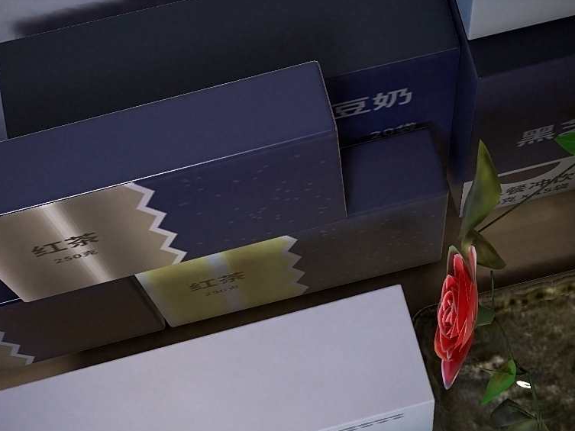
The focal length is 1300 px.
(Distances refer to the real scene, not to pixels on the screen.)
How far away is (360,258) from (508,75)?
226 mm

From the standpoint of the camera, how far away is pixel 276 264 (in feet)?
3.019

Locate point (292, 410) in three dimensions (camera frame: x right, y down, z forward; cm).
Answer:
(0.3, 11.3, 75.1)

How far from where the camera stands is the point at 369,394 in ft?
2.462

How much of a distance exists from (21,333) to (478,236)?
400 millimetres

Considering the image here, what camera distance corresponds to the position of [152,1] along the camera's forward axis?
0.877 meters

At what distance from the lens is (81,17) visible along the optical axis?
87.3 centimetres

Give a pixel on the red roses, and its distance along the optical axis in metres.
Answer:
(453, 319), 0.675 metres

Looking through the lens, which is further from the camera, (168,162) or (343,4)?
(343,4)

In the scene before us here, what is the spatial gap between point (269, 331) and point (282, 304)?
245 mm

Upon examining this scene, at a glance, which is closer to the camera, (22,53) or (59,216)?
(59,216)

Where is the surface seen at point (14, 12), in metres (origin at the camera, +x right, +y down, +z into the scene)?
(-0.178, -0.132, 0.846)

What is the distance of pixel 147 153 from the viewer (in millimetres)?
713

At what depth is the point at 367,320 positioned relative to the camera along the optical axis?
0.764 meters

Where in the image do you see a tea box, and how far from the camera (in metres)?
[132, 173], 0.710 metres

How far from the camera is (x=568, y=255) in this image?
100.6 cm

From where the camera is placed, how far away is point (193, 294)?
3.091 ft

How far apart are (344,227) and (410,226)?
5.8 cm

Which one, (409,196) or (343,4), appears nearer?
(343,4)
